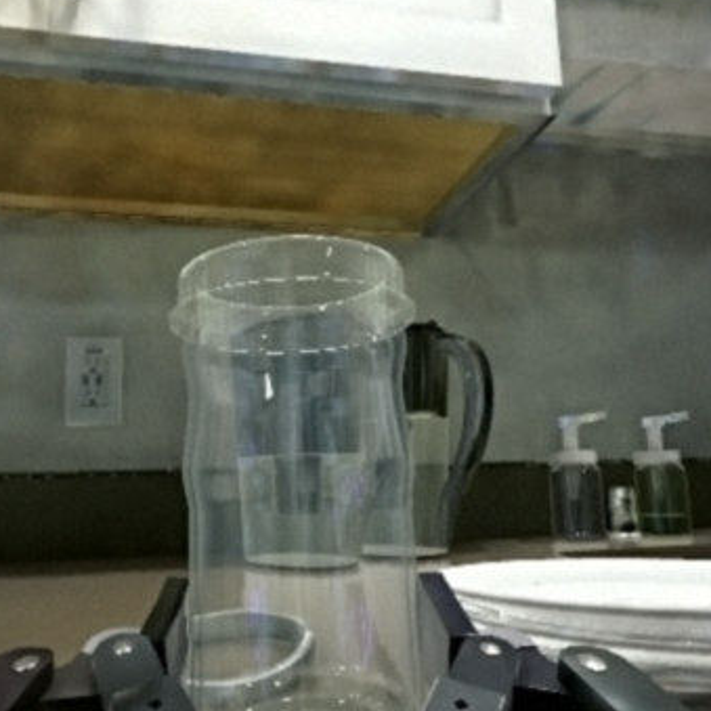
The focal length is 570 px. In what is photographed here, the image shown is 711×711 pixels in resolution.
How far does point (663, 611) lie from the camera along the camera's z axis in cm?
19.5

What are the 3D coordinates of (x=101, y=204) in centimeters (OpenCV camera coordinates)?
(-33.2, -19.5, 73.5)

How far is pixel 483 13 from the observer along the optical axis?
592 millimetres

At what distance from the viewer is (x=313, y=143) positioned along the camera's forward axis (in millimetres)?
654

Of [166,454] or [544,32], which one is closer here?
[544,32]

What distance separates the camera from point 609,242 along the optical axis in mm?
977

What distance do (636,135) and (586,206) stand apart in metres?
0.130

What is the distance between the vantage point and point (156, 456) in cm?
71.2

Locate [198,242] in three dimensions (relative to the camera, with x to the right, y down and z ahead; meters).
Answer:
(-0.220, -0.154, 0.789)

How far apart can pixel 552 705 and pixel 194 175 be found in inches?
27.18

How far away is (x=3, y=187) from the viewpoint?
0.689 m

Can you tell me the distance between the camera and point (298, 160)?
2.246 ft

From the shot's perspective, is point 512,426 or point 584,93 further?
point 512,426

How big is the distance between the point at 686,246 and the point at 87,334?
942 mm

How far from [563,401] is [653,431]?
0.123 meters

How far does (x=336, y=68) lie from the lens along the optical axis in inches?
20.96

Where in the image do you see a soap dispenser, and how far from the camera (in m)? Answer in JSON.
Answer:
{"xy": [569, 477], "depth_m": 0.775}

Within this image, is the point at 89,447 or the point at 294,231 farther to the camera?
the point at 294,231
